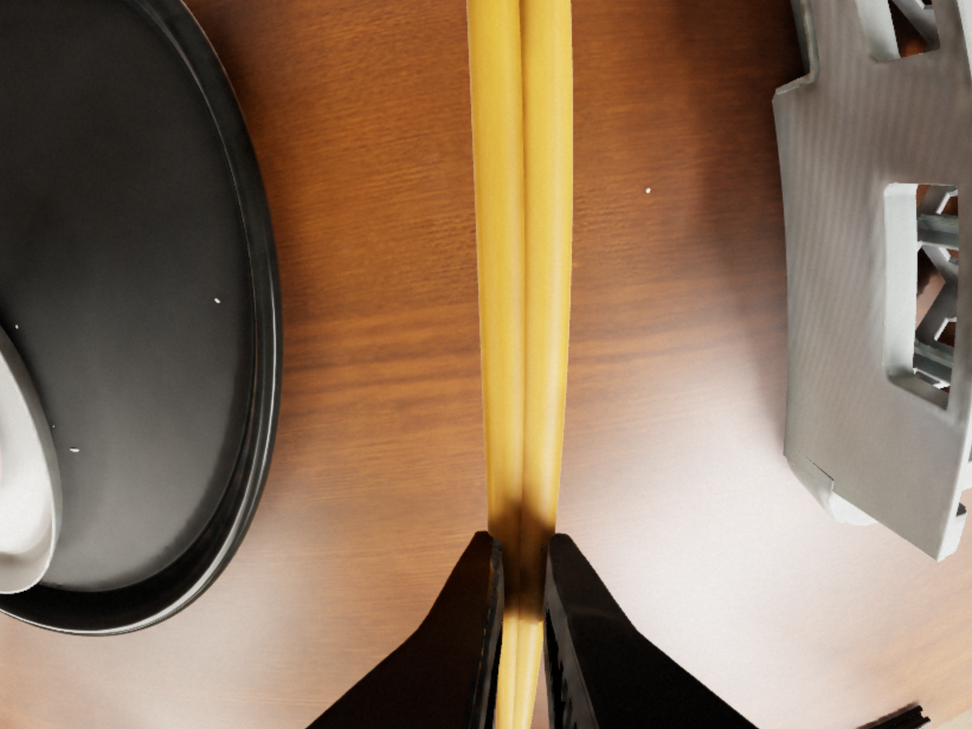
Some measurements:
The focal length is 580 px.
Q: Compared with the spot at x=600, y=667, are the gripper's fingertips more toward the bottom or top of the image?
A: The gripper's fingertips are closer to the top edge than the spot at x=600, y=667.
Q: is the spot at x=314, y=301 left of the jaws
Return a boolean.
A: True
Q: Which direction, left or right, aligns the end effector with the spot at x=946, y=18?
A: I'm going with right.
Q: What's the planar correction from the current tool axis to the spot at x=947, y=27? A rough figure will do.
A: It's 10 cm right and 11 cm up in the gripper's frame.
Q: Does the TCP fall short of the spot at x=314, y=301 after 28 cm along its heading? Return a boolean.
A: False
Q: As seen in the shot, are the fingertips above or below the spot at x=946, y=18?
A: In the shot, the fingertips are below the spot at x=946, y=18.
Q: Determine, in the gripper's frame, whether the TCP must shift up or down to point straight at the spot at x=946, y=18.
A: Move the gripper up.
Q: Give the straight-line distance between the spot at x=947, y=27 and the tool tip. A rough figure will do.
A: 16 cm from the fingertips.
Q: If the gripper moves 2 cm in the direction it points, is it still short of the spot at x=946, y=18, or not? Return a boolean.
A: True
